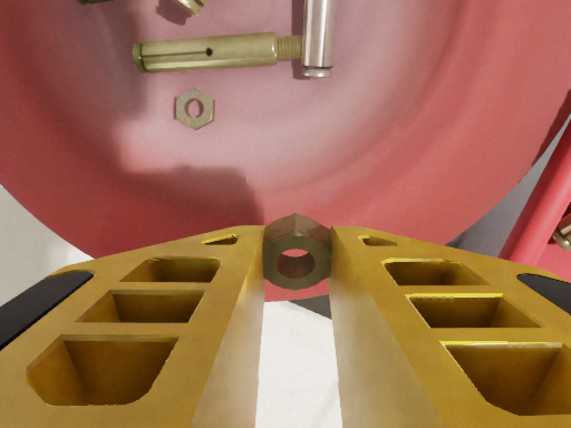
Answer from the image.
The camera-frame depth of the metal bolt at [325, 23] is fifteen centimetres.
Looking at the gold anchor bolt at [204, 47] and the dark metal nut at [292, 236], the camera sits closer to the dark metal nut.
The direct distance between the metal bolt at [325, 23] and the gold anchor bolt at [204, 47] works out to four centimetres.
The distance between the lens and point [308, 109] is seventeen centimetres.
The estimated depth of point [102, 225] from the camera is seventeen centimetres.
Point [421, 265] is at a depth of six centimetres.
